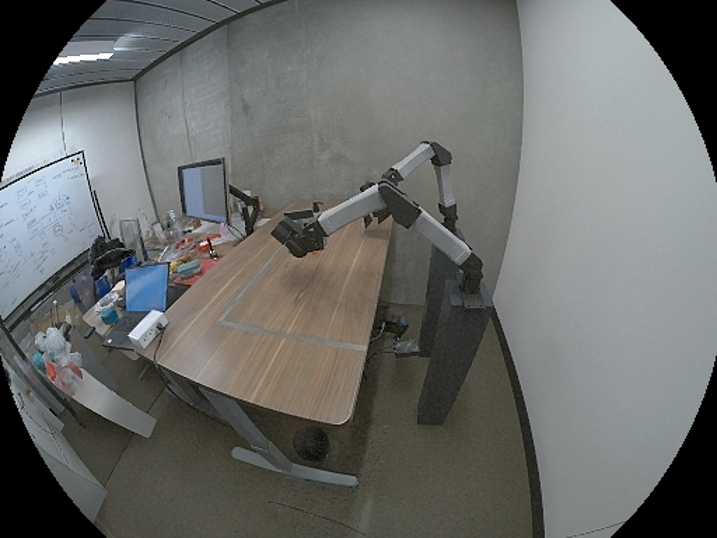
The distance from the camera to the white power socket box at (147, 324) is 60 cm.
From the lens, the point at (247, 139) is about 161 cm away.
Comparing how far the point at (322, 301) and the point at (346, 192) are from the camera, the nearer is the point at (322, 301).
